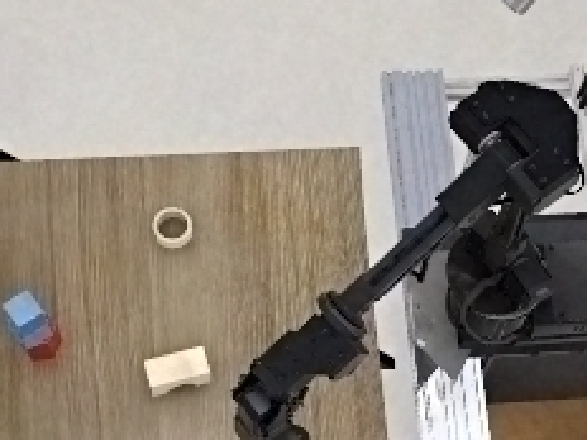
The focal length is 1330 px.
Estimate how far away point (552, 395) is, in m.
1.941
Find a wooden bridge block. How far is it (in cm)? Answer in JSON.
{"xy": [163, 370], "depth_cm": 133.2}
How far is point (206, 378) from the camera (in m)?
1.346
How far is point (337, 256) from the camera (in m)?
1.418
